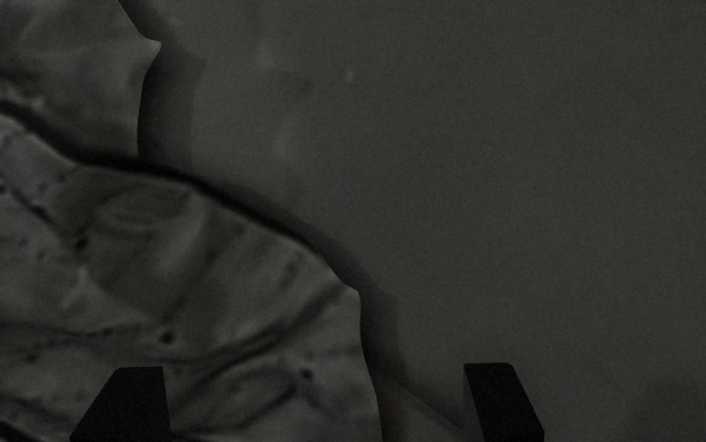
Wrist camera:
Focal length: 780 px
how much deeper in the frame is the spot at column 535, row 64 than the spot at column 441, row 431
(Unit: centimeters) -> Approx. 4.9 centimeters.
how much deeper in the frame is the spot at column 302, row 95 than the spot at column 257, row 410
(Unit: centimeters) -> Approx. 4.7 centimeters.
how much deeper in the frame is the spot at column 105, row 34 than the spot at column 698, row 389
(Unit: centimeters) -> Approx. 3.2 centimeters.
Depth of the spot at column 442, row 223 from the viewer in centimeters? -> Approx. 18.3 centimeters.
